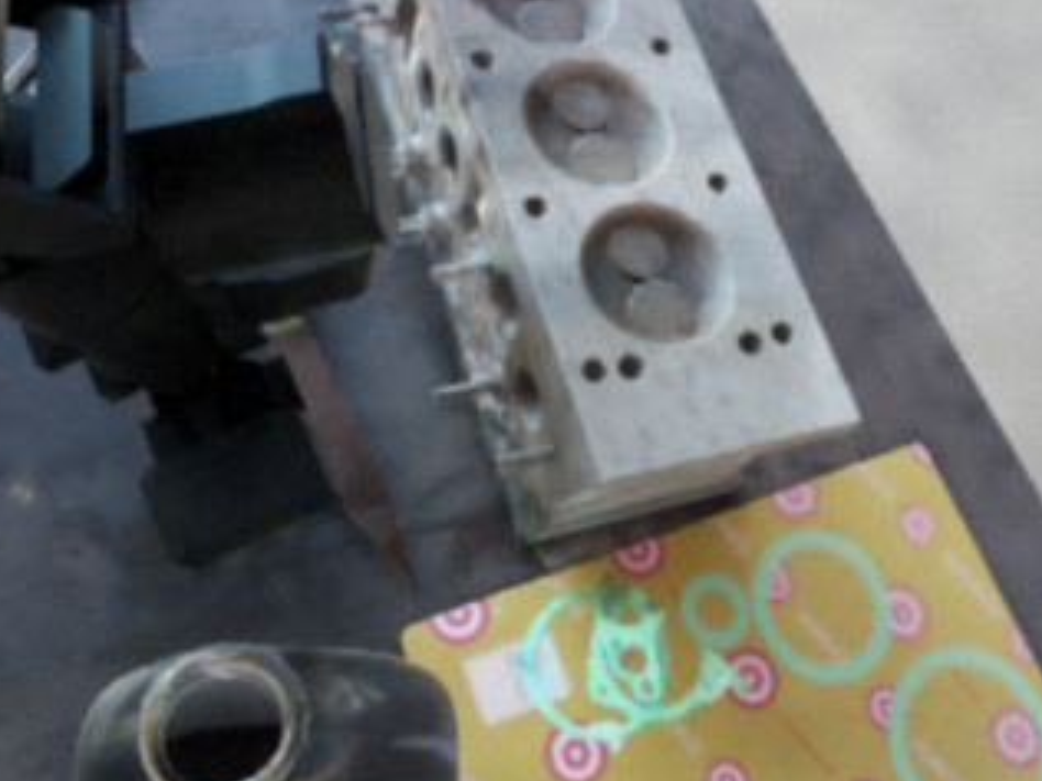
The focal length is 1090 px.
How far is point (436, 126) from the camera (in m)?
0.500
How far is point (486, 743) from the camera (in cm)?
46.7
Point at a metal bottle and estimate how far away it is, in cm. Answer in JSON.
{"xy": [179, 769], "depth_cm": 43.2}
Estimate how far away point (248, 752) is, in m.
0.442
